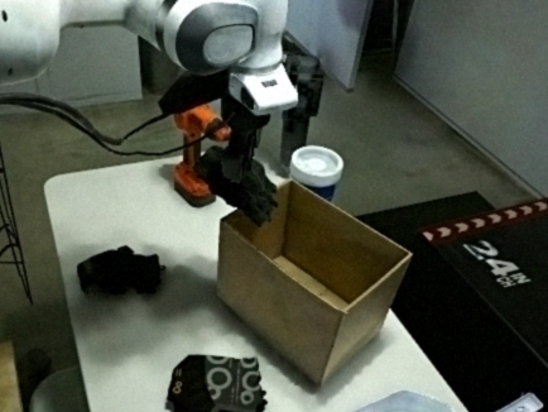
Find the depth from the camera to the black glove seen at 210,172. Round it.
Roughly 0.9 metres.
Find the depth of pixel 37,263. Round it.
Roughly 2.2 metres.
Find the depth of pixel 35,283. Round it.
Roughly 2.1 metres.
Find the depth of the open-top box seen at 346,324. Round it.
Roughly 0.8 metres.
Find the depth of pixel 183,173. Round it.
Roughly 1.3 metres.
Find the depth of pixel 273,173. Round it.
Roughly 1.4 metres.
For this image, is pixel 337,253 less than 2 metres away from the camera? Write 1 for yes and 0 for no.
1
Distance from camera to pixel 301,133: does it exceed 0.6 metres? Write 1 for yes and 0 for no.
1
